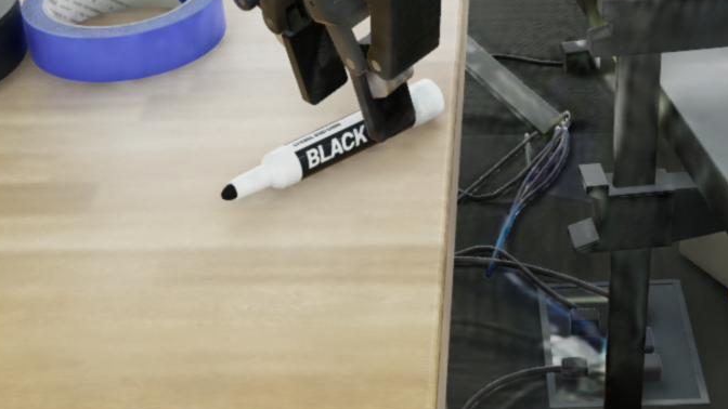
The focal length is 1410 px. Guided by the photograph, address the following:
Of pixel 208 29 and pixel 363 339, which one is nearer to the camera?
pixel 363 339

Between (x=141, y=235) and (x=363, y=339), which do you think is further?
(x=141, y=235)

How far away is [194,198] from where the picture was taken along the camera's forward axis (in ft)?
1.983

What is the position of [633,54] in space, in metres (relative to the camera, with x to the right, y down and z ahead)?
(0.116, -0.065, 0.609)

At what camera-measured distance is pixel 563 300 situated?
1745 mm

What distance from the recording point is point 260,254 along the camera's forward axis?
0.564 meters

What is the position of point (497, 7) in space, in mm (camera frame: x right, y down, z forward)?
(238, -351, 2511)

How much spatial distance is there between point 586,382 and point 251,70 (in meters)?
1.004

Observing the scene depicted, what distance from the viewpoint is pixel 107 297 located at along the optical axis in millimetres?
547

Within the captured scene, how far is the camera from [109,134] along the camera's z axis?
2.161ft

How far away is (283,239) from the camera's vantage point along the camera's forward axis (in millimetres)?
572

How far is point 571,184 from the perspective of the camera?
1.987m

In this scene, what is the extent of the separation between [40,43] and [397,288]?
269 millimetres

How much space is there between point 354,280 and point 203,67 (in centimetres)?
20.9

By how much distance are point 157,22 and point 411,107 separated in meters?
0.168

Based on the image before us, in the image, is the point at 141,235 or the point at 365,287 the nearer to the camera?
the point at 365,287

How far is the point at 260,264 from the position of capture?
0.558m

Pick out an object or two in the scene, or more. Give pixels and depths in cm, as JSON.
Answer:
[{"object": "blue tape roll", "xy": [56, 23], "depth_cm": 70.9}, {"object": "white marker", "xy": [351, 133], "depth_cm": 61.2}]
